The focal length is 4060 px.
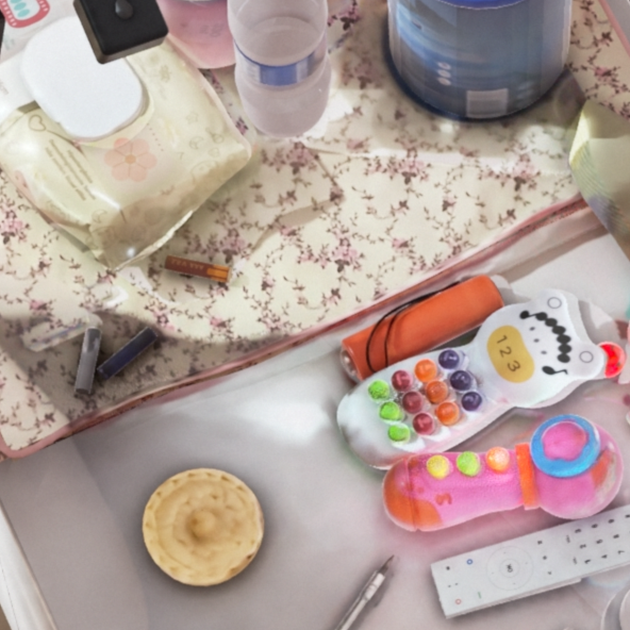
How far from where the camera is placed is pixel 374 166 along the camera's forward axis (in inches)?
104.54

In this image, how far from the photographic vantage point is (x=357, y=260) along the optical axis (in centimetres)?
262.7

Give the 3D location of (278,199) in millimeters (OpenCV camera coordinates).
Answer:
(-24, -75, 2647)

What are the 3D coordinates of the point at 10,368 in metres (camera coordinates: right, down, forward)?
(-0.195, 0.034, 2.602)

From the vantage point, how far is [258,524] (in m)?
2.549

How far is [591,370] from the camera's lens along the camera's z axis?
256.8 centimetres

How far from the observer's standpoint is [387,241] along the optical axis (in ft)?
8.634

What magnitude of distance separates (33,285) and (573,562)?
396 mm

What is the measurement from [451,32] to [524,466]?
11.01 inches

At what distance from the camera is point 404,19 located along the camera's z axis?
2597 millimetres

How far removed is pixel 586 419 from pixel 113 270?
12.57 inches

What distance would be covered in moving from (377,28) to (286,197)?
138 mm

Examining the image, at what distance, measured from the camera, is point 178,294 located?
103.17 inches

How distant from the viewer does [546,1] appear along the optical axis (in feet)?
8.385
